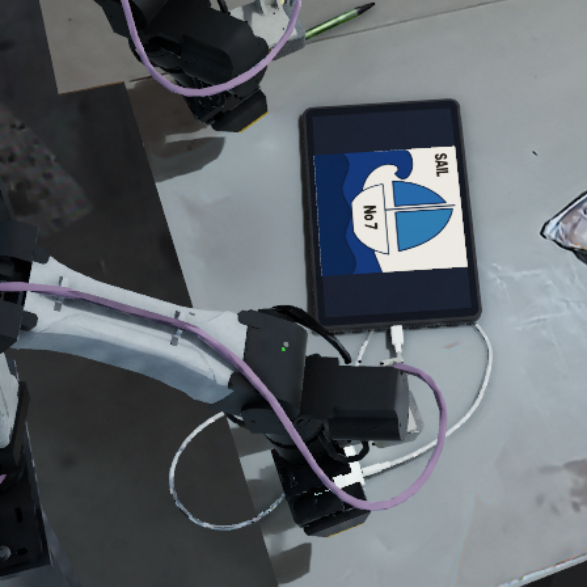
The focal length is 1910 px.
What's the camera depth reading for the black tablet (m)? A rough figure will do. 1.9 meters.
